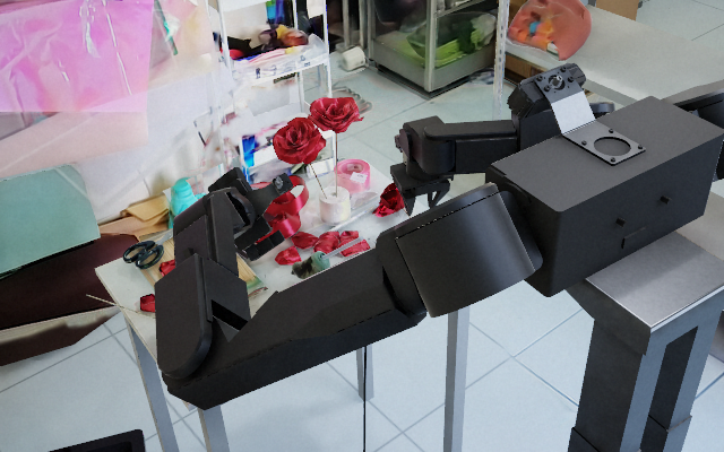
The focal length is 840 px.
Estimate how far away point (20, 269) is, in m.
2.430
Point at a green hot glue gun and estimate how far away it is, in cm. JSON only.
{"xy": [299, 269], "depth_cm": 145.8}
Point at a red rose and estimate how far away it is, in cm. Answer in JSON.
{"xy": [341, 109], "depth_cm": 151.0}
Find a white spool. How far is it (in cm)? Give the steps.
Position in the image: (337, 210)
Opposite edges: (319, 206), (350, 206)
Span in pixels = 350 - 319 = 31 px
Actual span ≈ 6.0 cm
Distance from the camera = focal length * actual span / span in pixels = 840 * 6.0 / 31 = 162.6 cm
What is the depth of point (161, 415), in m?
1.784
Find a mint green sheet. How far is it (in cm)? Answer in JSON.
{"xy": [55, 226], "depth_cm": 235.2}
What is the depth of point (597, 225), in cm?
89.4
